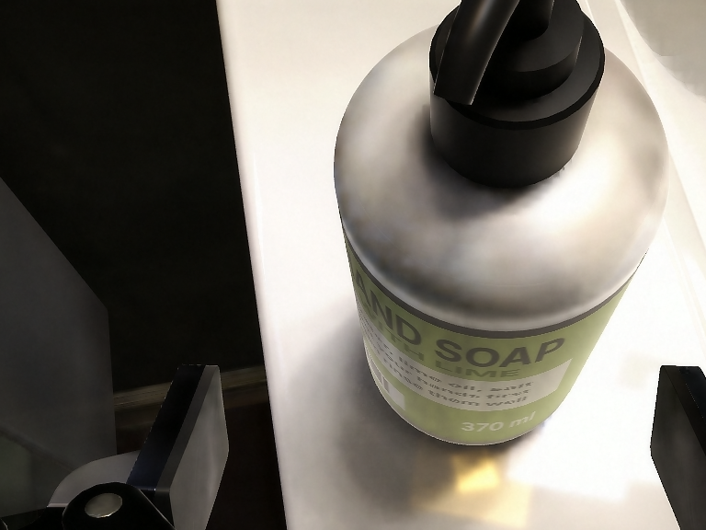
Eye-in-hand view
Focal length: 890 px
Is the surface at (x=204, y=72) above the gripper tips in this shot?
Yep.
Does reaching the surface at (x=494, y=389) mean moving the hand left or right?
right
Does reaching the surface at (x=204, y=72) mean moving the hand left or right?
left
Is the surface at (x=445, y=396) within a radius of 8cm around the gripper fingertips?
Yep.
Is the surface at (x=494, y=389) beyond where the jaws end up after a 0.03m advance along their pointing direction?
Nope.
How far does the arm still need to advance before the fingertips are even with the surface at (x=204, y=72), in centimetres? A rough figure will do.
42
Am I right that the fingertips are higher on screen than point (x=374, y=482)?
Yep.
